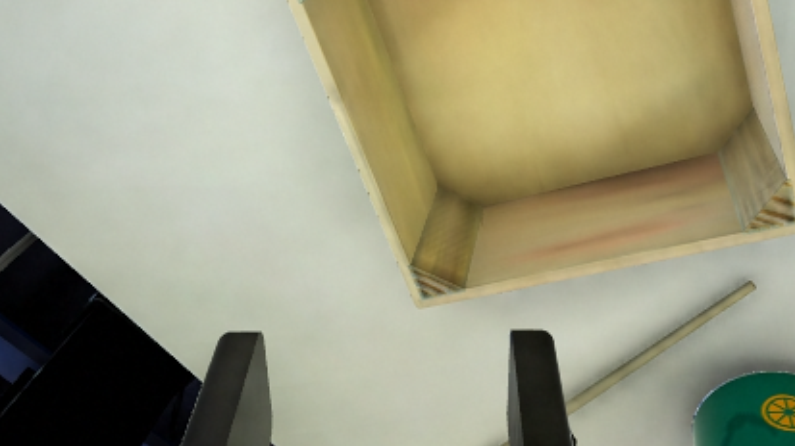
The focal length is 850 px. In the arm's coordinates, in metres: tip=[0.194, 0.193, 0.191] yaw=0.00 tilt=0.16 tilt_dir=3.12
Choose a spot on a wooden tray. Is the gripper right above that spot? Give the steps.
Wooden tray: pixel (476, 68)
Spot straight below the gripper: (502, 27)
Offset right in the picture: about -0.009 m
Offset up in the picture: about -0.016 m
Picture right, in the arm's axes = (cos(yaw), sin(yaw)) = (cos(0.00), sin(0.00)) = (1.000, 0.000)
Picture up, in the arm's axes = (-sin(yaw), cos(yaw)) = (0.000, 1.000)
Move = offset right * picture right + offset up * picture up = -0.009 * (1.000, 0.000) + (-0.016) * (0.000, 1.000) = (-0.009, -0.016) m
Target = tip + move = (0.194, 0.193) + (-0.009, -0.016) = (0.185, 0.177) m
Length of the move = sqrt((-0.009)^2 + (-0.016)^2) = 0.018 m
Lined up (within 0.02 m)? 0.018 < 0.02, so yes
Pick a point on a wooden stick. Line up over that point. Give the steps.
Wooden stick: pixel (611, 381)
Spot straight below the gripper: (502, 27)
Offset right in the picture: about 0.052 m
Offset up in the picture: about -0.153 m
Picture right, in the arm's axes = (cos(yaw), sin(yaw)) = (cos(0.00), sin(0.00)) = (1.000, 0.000)
Picture up, in the arm's axes = (-sin(yaw), cos(yaw)) = (0.000, 1.000)
Move = offset right * picture right + offset up * picture up = 0.052 * (1.000, 0.000) + (-0.153) * (0.000, 1.000) = (0.052, -0.153) m
Target = tip + move = (0.194, 0.193) + (0.052, -0.153) = (0.246, 0.040) m
Length of the move = sqrt(0.052^2 + (-0.153)^2) = 0.162 m
Lined up before the move (within 0.02 m)? 0.162 >= 0.02, so no
